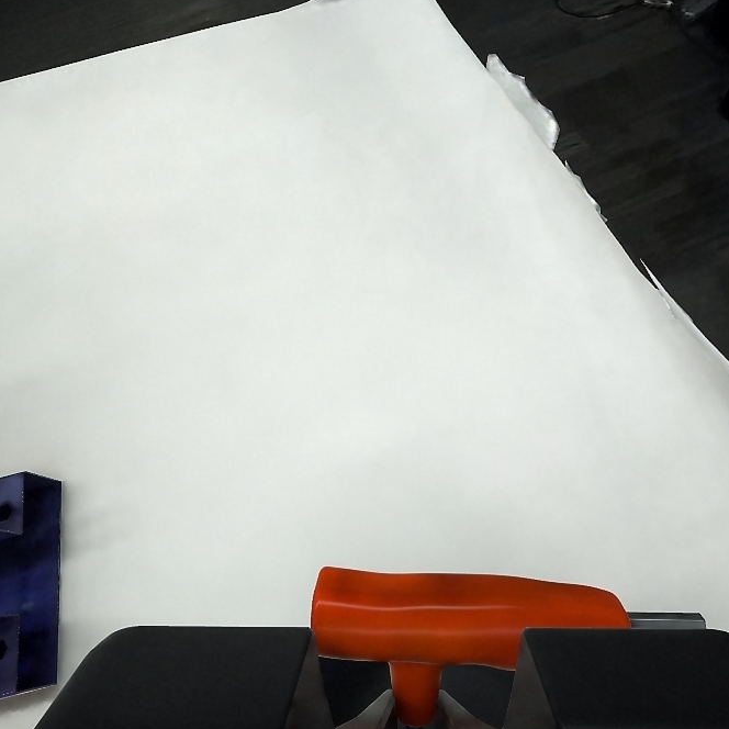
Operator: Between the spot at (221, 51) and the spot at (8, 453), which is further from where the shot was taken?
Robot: the spot at (221, 51)
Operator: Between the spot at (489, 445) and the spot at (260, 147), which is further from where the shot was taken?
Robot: the spot at (260, 147)
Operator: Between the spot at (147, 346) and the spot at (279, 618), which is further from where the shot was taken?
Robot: the spot at (147, 346)
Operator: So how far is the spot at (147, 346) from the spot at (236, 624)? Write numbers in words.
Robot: twenty-one centimetres
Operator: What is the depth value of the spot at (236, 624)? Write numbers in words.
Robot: thirty centimetres
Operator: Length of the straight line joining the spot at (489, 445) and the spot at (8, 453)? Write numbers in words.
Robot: thirty-three centimetres
